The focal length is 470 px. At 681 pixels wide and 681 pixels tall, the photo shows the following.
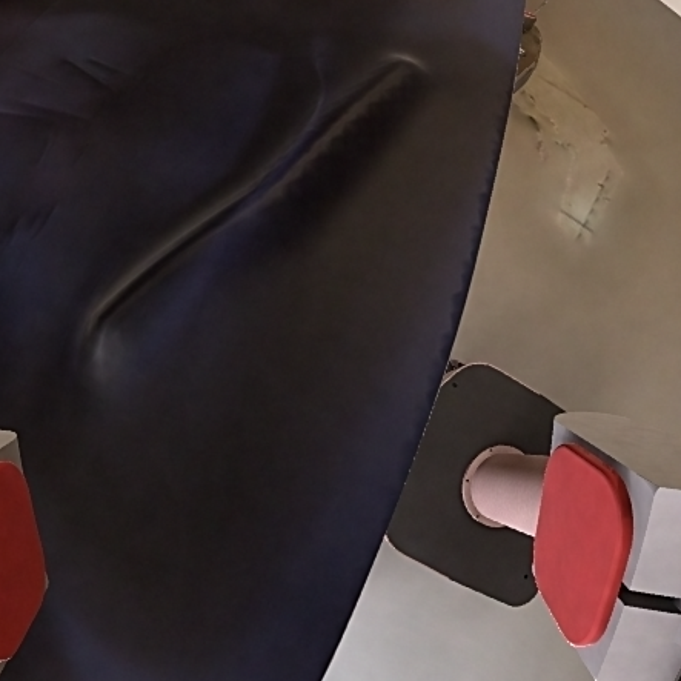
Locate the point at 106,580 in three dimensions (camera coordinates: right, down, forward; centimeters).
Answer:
(-9.8, 10.0, 16.0)

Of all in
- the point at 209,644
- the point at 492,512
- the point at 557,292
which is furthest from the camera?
the point at 557,292

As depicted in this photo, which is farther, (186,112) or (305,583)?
(186,112)

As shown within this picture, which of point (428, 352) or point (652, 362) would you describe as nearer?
point (428, 352)

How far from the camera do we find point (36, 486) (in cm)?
16.8

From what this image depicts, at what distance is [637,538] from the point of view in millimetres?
51

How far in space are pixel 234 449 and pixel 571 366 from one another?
4.683 feet

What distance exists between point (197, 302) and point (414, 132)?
13.1 cm

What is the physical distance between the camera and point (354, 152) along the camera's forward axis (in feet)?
0.65

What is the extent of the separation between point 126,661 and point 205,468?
0.10m

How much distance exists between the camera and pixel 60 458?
0.17 metres

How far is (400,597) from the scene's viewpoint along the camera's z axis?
3.866 ft

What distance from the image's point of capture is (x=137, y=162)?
20.7cm

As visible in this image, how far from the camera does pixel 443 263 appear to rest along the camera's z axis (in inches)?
7.99

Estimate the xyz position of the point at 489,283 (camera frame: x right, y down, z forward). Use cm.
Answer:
(46.1, -18.1, 139.3)

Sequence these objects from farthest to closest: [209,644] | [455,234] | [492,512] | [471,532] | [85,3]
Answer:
1. [471,532]
2. [492,512]
3. [85,3]
4. [455,234]
5. [209,644]

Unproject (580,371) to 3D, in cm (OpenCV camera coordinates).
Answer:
(77.6, 7.8, 137.3)

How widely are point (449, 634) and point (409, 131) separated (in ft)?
4.55

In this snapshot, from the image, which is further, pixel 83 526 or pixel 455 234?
pixel 455 234

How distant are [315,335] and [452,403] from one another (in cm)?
90.5

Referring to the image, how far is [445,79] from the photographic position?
0.22 metres

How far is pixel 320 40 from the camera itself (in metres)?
0.23

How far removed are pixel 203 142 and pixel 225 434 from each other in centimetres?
14.0
